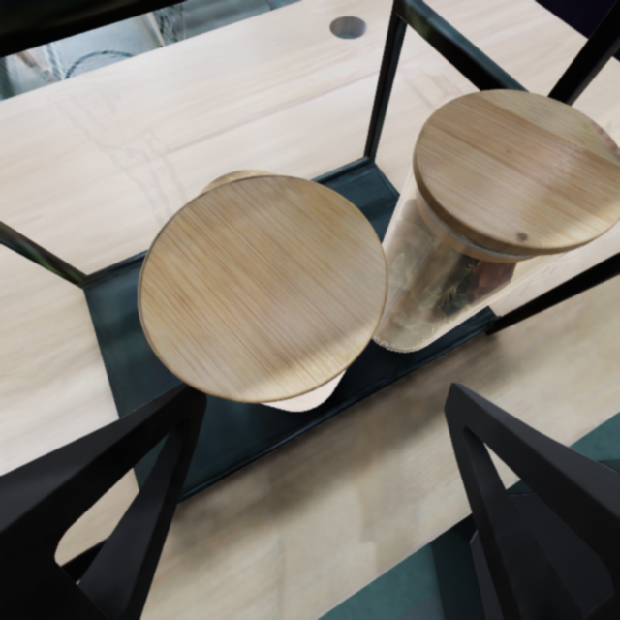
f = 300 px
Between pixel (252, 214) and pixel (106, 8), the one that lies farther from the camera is pixel (106, 8).
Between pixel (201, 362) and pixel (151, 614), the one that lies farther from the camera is pixel (151, 614).
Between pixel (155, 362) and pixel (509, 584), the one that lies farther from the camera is pixel (155, 362).
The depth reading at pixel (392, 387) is 0.234 metres.
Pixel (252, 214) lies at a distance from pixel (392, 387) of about 0.191 metres.
